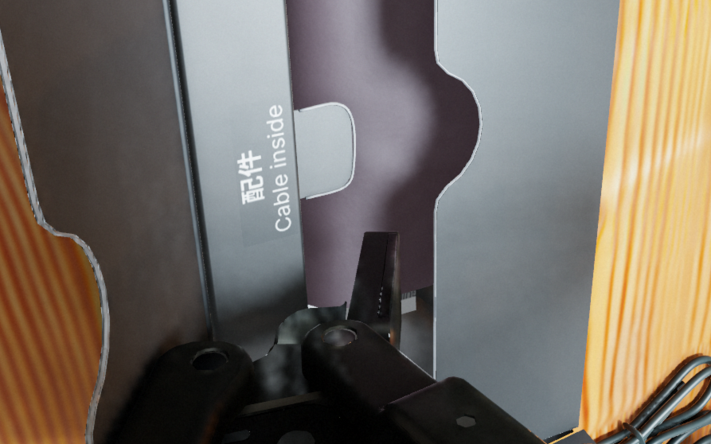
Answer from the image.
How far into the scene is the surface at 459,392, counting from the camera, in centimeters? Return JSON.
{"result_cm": 9.6}
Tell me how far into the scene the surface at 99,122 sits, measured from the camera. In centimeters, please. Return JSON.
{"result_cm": 9.8}
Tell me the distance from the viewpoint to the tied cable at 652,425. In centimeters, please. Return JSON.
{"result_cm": 31.4}
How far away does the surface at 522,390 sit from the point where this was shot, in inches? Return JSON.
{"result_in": 7.7}
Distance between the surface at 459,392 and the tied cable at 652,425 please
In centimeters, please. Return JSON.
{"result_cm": 25.1}
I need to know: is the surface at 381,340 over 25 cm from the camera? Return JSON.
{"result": false}
